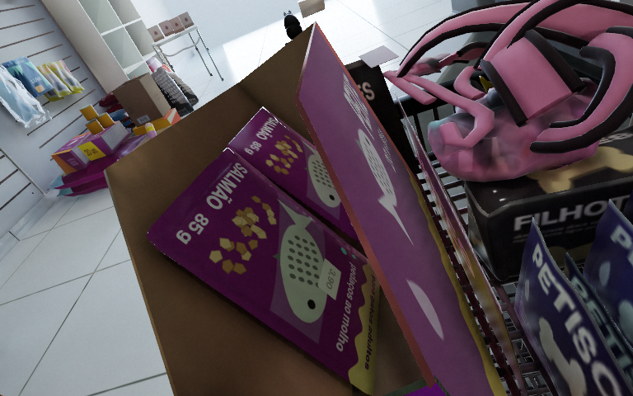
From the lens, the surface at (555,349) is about 16 cm away.
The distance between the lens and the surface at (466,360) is 12 cm.
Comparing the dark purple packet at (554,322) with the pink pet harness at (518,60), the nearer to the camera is the dark purple packet.
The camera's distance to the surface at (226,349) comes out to 15 cm.
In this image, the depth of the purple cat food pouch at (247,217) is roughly 20 cm.
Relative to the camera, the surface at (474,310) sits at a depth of 24 cm.
